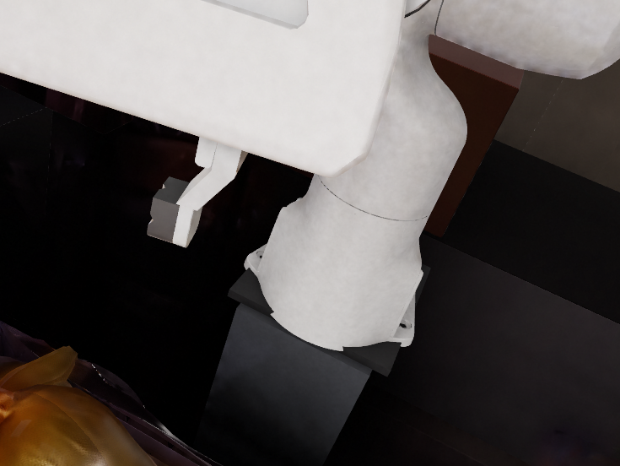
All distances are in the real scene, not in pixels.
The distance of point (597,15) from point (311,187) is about 254 millimeters.
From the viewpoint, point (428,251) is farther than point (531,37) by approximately 727 millimeters.
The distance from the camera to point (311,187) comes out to 569 millimeters.
